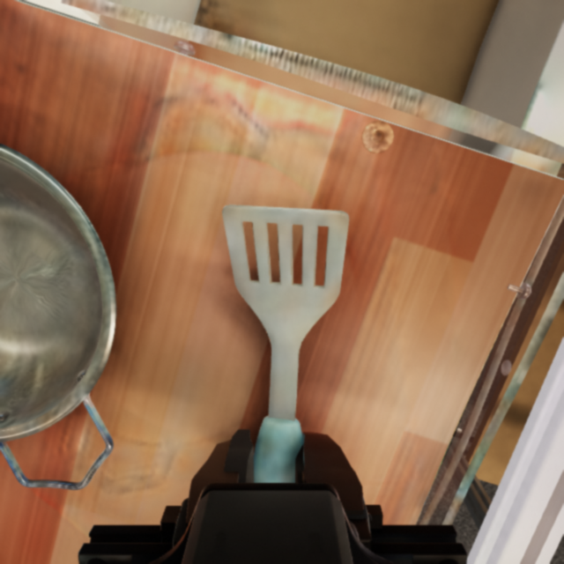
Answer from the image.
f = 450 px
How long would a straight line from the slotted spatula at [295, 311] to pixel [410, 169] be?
They're about 6.1 cm apart.
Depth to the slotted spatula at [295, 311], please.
14.4 cm, roughly.
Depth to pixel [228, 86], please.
Depth: 14.8 cm.
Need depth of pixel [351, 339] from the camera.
Approximately 16.4 cm.
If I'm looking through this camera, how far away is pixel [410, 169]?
Roughly 15.1 cm.
